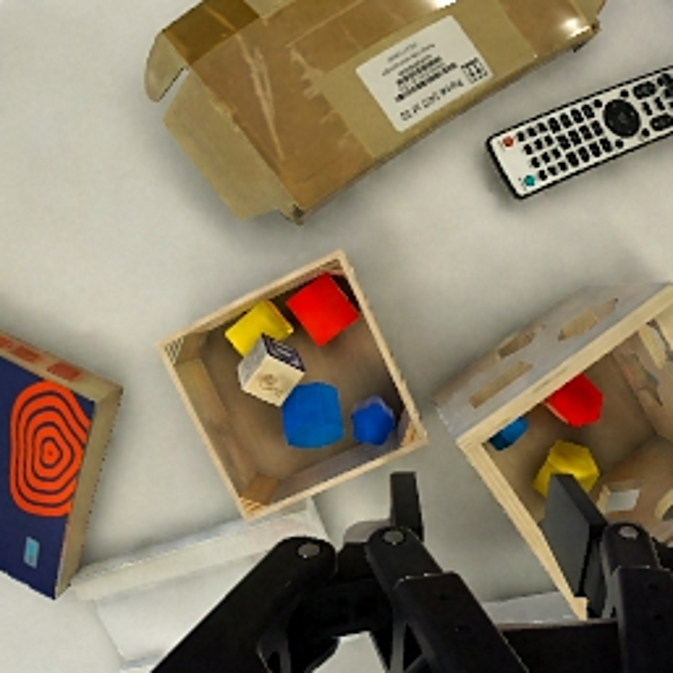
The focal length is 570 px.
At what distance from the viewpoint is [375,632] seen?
0.116m

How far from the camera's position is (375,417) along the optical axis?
371mm

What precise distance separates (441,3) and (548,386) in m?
0.256

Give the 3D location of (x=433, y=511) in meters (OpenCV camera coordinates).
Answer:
(0.073, 0.131, 0.408)

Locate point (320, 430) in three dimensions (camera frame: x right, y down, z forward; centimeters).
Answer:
(-1.0, 5.9, 35.4)

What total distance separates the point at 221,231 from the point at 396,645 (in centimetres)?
35.3

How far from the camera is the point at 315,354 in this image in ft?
1.326

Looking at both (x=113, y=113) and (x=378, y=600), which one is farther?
(x=113, y=113)

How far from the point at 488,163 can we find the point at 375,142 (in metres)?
0.094

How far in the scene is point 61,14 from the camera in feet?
1.334

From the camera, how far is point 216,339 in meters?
0.408

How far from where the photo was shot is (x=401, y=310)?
40.2 centimetres

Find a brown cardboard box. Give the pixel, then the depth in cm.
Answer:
(360, 51), 33.5 cm

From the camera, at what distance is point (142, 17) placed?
1.321 feet

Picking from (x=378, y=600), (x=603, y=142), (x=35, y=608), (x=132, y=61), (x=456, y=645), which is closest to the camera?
(x=456, y=645)

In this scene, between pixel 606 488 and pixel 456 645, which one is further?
pixel 606 488

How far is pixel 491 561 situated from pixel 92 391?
328 mm

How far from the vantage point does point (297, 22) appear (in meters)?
0.327

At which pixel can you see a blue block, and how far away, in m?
[320,404], 0.353 m

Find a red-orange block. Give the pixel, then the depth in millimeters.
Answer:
[318, 312], 384 millimeters
